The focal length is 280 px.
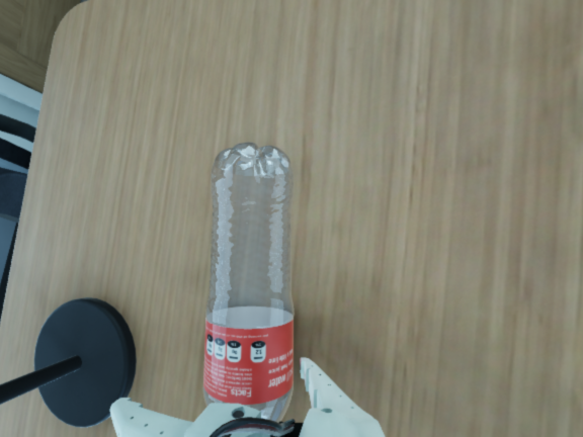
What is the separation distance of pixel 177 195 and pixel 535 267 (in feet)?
0.946

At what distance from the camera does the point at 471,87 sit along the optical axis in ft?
0.713

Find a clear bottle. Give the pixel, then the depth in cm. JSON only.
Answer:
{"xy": [248, 314], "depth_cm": 17.4}

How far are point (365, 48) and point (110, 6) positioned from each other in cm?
29.7

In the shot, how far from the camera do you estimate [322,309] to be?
22.5cm

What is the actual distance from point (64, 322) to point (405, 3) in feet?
1.398

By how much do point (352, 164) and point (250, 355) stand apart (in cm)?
16.1

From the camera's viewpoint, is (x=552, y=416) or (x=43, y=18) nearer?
(x=552, y=416)

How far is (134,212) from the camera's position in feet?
0.902

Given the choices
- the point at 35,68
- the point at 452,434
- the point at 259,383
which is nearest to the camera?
the point at 259,383

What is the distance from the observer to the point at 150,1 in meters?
0.296

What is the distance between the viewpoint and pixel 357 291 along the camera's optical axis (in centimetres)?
22.1

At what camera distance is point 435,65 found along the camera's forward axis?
22.4cm

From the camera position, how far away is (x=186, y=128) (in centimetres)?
27.0

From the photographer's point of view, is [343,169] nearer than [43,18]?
Yes

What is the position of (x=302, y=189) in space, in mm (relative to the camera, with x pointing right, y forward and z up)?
(8, 238, 24)

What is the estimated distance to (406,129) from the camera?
22.4 centimetres

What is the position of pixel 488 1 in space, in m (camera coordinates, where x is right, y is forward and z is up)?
(0.148, 0.220, 0.164)
